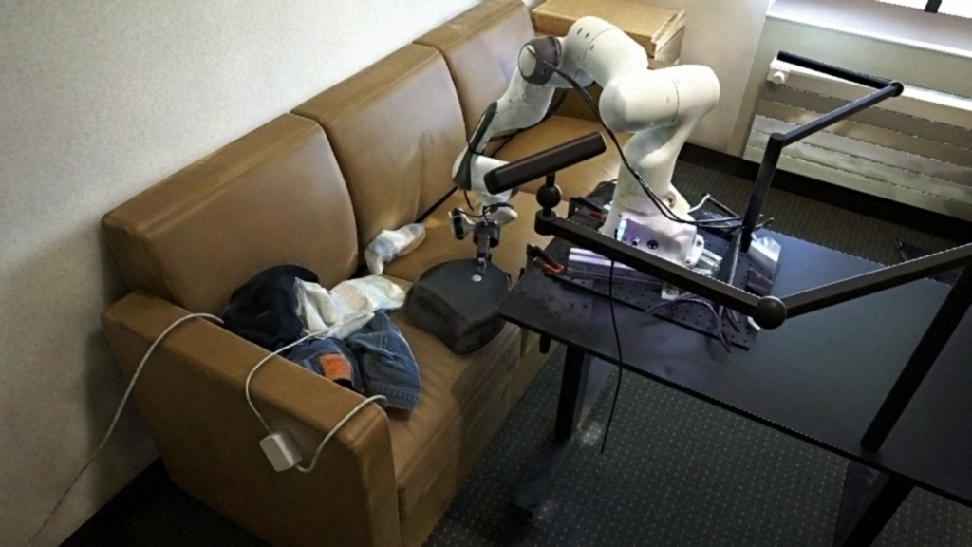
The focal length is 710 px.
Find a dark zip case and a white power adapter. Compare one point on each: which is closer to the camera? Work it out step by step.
Dark zip case: pixel (456, 300), depth ≈ 177.6 cm
White power adapter: pixel (276, 454), depth ≈ 138.0 cm
Comparison: 138.0 < 177.6
Closer to the camera: white power adapter
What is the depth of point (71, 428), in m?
1.653
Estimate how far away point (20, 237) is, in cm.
138.5
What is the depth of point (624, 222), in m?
1.503
